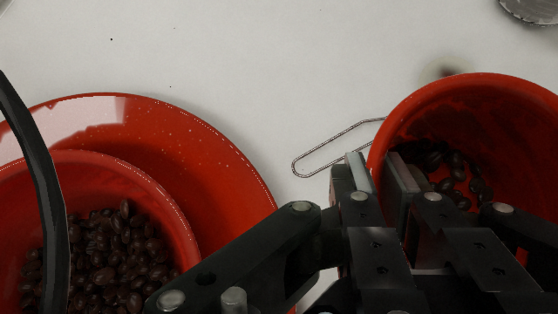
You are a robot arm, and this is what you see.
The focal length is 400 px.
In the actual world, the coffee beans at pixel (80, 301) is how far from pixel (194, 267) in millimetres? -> 197 mm
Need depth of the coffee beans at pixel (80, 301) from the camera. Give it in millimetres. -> 251 mm
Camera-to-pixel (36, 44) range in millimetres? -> 304 mm
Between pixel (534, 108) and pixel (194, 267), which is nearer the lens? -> pixel (194, 267)
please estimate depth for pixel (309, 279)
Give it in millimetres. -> 122 mm
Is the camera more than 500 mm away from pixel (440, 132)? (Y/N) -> N
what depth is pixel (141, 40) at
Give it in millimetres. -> 300 mm
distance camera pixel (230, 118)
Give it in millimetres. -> 286 mm
